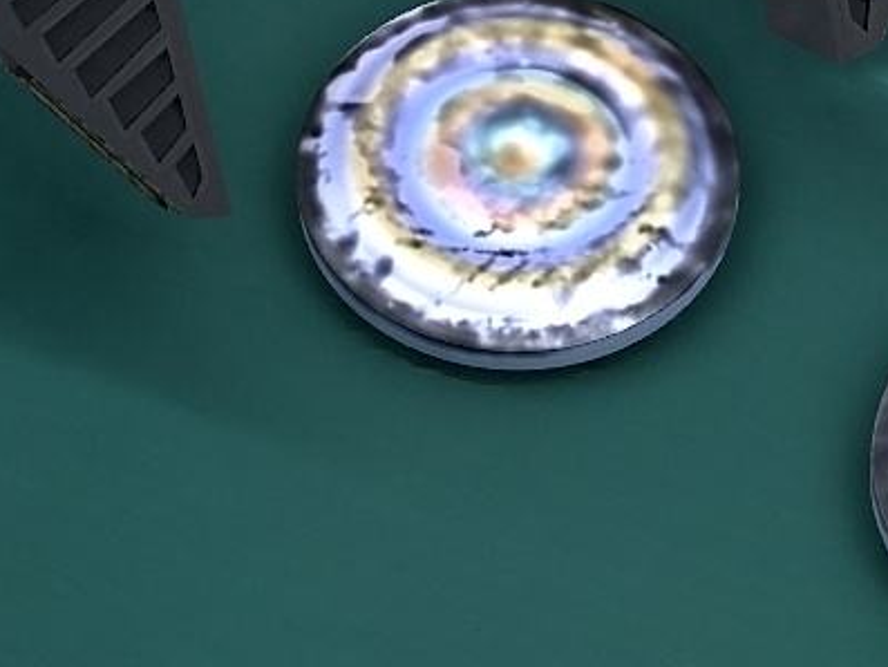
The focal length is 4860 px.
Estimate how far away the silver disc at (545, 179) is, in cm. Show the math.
Real span ≈ 4.7 cm
Edge pixels: (295, 179), (739, 179)
Span in pixels = 739 − 295 = 444 px
Depth = focal length × real span / span in pixels = 4860 × 4.7 / 444 = 51.4 cm
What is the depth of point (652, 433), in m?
0.506
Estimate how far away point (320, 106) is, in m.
0.521
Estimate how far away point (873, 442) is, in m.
0.499
